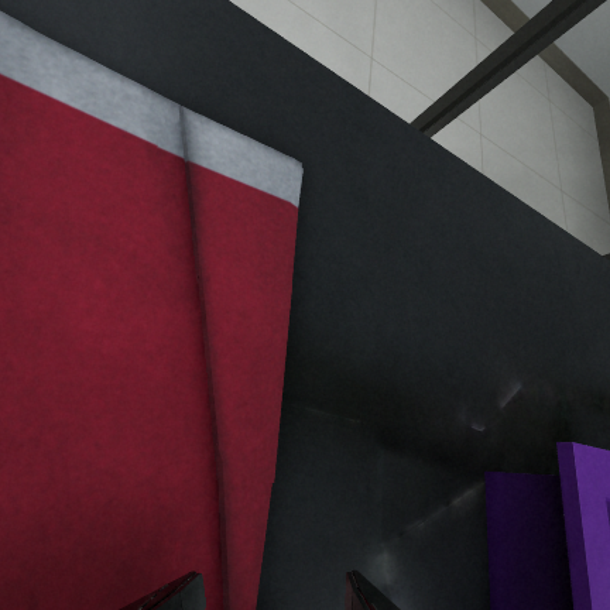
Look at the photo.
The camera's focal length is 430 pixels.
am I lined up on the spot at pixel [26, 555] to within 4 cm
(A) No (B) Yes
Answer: A
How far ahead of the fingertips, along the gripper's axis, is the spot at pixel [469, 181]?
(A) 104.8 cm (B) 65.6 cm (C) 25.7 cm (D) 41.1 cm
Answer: C
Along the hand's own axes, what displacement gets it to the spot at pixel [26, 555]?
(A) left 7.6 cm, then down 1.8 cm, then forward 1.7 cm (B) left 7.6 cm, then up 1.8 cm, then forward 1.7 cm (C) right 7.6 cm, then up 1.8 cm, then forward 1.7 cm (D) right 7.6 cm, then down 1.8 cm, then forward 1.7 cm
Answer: A
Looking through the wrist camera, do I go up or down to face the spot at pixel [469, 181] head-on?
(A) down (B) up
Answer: B
